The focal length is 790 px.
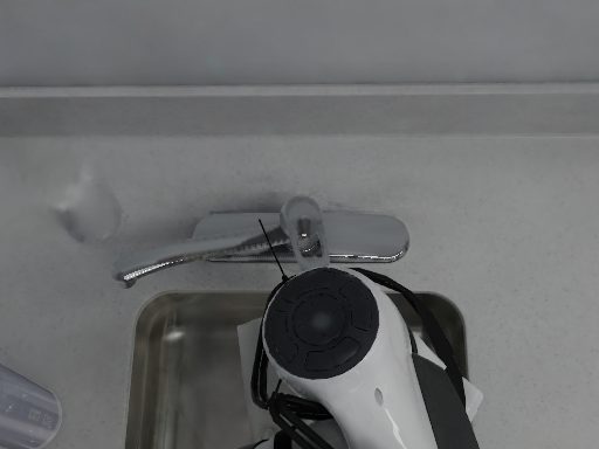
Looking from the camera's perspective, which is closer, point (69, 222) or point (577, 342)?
point (577, 342)

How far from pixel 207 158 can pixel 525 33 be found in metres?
0.406

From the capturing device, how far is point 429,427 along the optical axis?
1.489ft

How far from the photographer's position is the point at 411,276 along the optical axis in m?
0.924

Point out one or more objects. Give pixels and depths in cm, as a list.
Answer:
- chrome tap handle (296, 212): 84.4 cm
- chrome tap spout (138, 263): 78.5 cm
- tap base plate (364, 233): 93.0 cm

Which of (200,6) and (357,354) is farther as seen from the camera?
(200,6)

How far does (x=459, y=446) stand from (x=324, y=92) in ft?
1.747

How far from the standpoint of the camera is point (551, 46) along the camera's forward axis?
833 millimetres

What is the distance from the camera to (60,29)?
2.682ft

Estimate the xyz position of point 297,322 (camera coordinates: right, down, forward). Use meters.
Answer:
(-0.001, 0.056, 0.455)

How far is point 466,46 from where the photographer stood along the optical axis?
2.740ft

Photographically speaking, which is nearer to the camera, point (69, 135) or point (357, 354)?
point (357, 354)

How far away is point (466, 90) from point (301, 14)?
22.4 cm

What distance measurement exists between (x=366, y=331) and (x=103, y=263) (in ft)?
1.871

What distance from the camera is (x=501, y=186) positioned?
37.89 inches

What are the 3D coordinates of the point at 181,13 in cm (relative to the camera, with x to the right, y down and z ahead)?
(-11.7, -21.0, 78.9)

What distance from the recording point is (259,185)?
97.5cm

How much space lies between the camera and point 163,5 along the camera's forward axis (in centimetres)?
77.8
